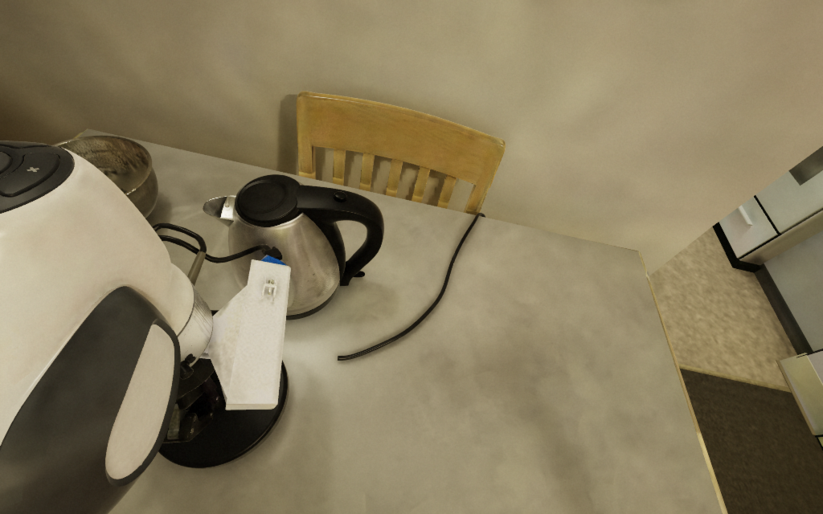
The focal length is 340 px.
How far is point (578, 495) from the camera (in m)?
0.457
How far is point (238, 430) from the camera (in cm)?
40.5
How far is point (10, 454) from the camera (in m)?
0.116
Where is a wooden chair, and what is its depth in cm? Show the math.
Pixel: (349, 133)
Edge pixels: (297, 129), (495, 173)
Size in pixels = sqrt((495 - 297)^2 + (173 - 129)^2) = 203 px
Actual size: about 41.6 cm
Distance = focal length * actual size / size in pixels = 340 * 41.6 / 203 = 69.7 cm
